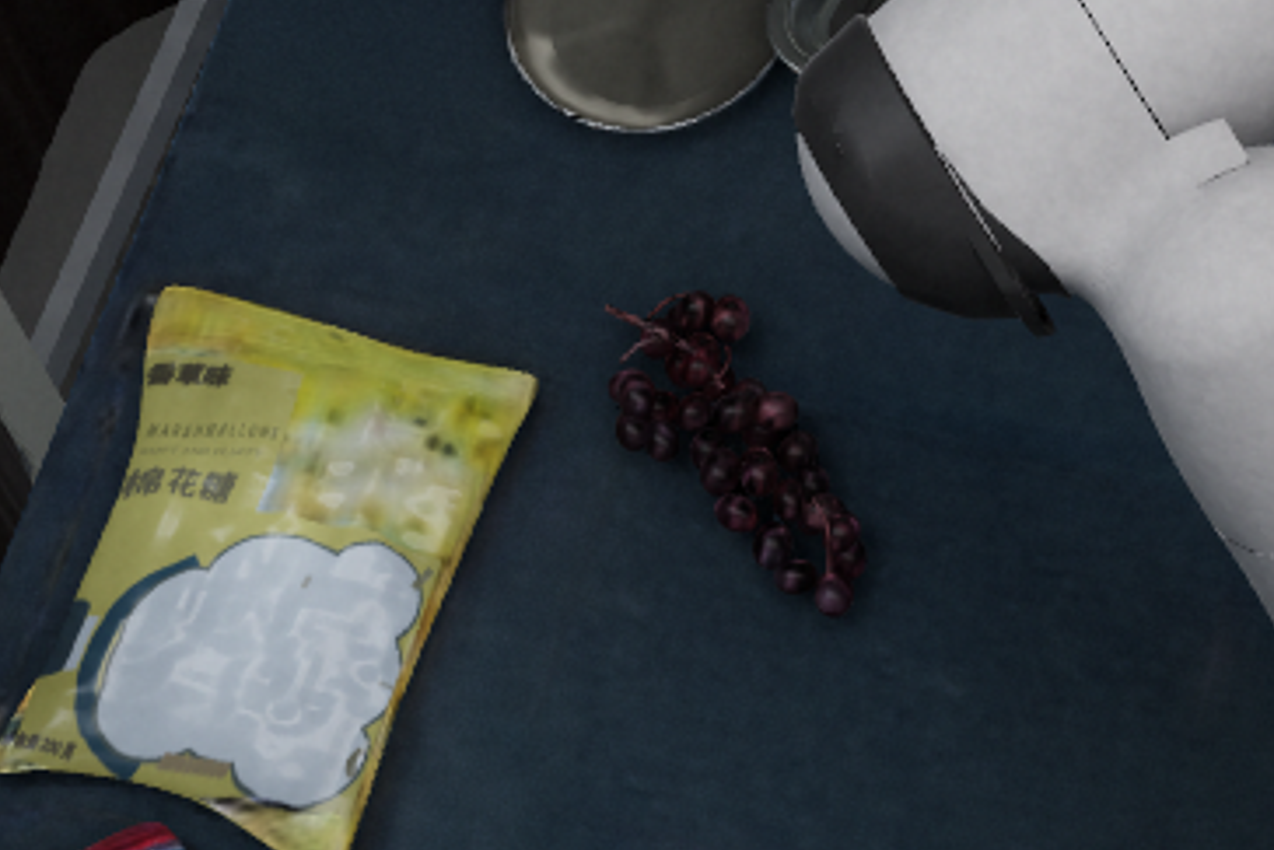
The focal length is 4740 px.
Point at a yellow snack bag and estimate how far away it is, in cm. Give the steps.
Location: (341, 452)
Opposite edges: (183, 796), (352, 332)
Size in the image = √((352 - 183)² + (796 - 332)²) = 494 px
Actual size ≈ 22.6 cm
Depth = focal length × actual size / size in the image = 4740 × 22.6 / 494 = 216.9 cm
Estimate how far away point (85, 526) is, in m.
2.177
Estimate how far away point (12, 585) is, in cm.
217.1
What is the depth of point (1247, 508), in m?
1.513
